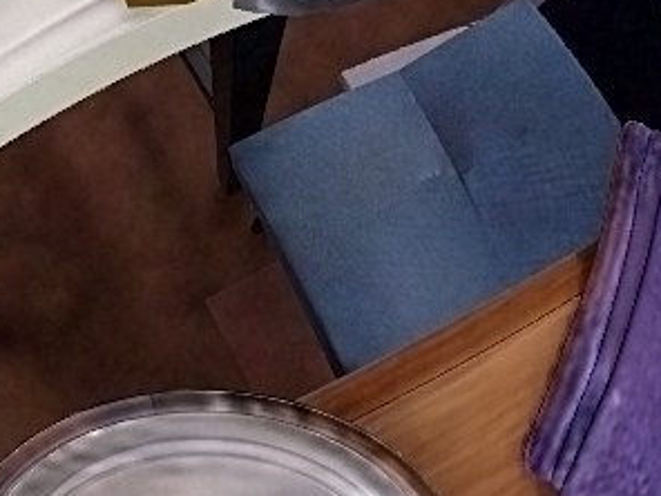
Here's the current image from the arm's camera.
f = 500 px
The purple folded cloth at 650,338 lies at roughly 0.11 m from the camera.
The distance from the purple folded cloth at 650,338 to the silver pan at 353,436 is 0.09 m.
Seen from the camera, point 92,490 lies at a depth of 0.07 m.
